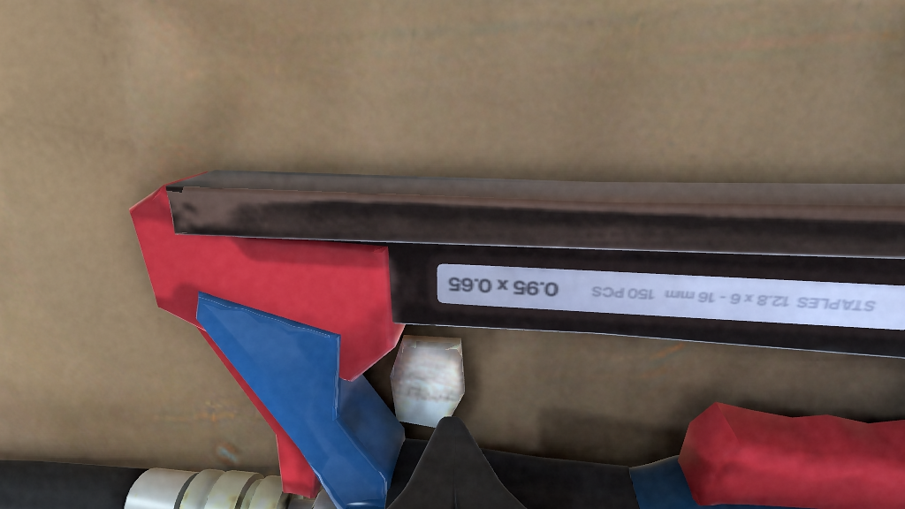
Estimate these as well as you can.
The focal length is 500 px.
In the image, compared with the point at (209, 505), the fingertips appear higher.
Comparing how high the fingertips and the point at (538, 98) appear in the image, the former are lower.
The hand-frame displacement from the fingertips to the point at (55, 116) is 4 in to the left, 3 in up and 1 in forward.
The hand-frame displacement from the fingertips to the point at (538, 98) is 1 in to the right, 3 in up and 1 in forward.
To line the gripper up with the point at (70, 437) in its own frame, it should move 5 in to the left and 1 in down.
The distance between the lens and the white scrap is 5 in.
